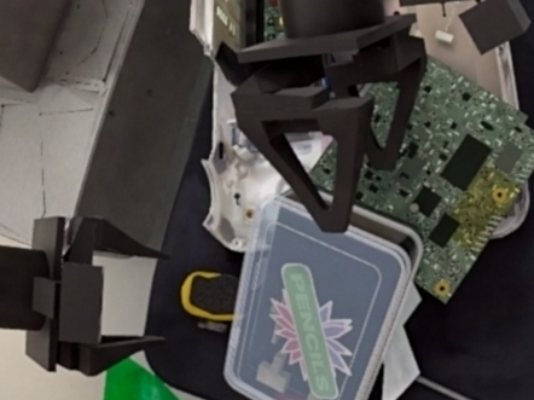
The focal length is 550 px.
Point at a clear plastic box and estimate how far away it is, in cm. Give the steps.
Pixel: (305, 354)
Edge pixels: (239, 282), (391, 338)
Size in pixels = √((391 - 239)² + (338 - 282)²) = 162 px
Actual size ≈ 11.0 cm
Depth = focal length · actual size / size in pixels = 550 · 11.0 / 162 = 37.3 cm
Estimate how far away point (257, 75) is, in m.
0.28
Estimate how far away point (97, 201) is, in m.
0.58
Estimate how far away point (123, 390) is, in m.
0.53
